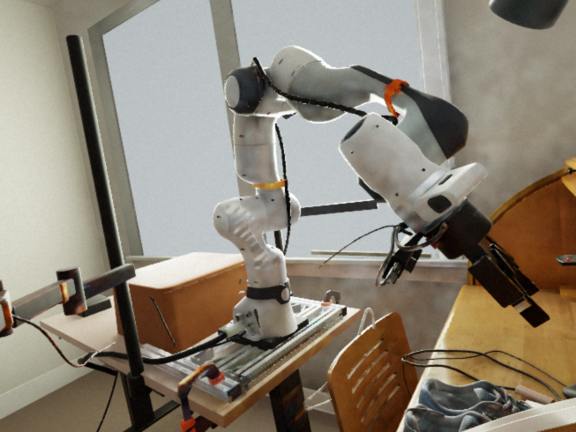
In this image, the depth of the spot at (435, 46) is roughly 1285 millimeters.
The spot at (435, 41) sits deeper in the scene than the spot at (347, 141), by 772 millimeters.
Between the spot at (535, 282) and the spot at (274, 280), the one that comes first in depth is the spot at (274, 280).
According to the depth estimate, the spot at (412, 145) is 491 millimeters from the camera.
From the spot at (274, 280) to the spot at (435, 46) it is 1002 millimeters.
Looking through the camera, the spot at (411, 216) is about 487 millimeters away.
